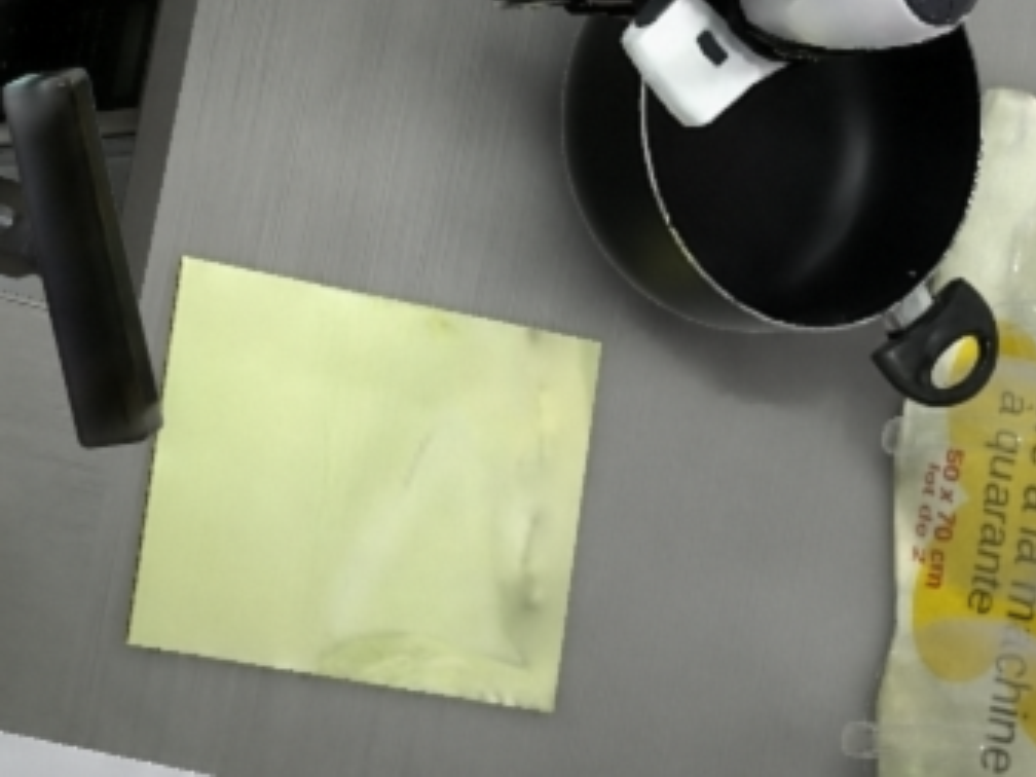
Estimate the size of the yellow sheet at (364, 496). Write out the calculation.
Physical span ≈ 21.1 cm
Endpoints: (335, 677), (396, 299)
Span in pixels = √((396 − 335)² + (677 − 299)²) = 383 px
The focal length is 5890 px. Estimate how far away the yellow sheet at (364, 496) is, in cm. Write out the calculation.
Depth = focal length × physical span / span in pixels = 5890 × 21.1 / 383 = 324.5 cm
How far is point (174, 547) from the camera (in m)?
3.16
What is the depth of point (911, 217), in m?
3.42
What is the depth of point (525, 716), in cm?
330.0
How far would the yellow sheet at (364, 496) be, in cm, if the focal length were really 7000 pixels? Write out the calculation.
Depth = focal length × physical span / span in pixels = 7000 × 21.1 / 383 = 385.6 cm
